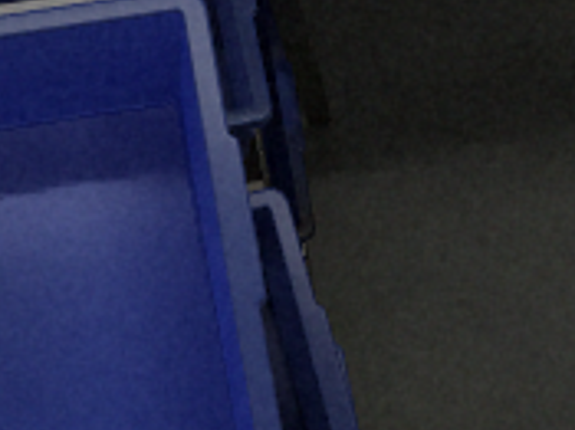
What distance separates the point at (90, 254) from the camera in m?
1.55 m
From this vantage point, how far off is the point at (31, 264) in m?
1.54 m
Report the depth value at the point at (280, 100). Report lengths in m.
2.59 m
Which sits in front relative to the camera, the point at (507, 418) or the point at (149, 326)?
the point at (149, 326)
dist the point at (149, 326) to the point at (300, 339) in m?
0.29 m
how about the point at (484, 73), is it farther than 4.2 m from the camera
no
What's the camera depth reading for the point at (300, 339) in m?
1.80 m
